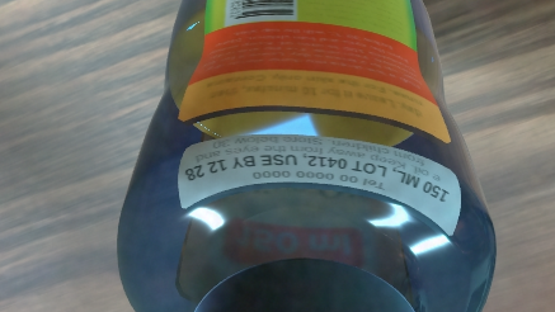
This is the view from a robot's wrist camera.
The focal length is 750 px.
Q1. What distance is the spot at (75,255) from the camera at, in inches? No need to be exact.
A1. 11 inches

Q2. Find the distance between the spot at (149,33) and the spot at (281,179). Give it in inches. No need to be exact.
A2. 6 inches

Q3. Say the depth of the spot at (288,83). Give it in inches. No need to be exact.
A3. 5 inches

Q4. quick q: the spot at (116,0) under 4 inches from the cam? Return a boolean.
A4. false

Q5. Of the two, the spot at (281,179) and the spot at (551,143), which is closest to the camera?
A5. the spot at (281,179)

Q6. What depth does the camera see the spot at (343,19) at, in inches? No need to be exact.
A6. 6 inches

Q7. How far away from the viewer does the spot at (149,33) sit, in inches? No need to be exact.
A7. 9 inches

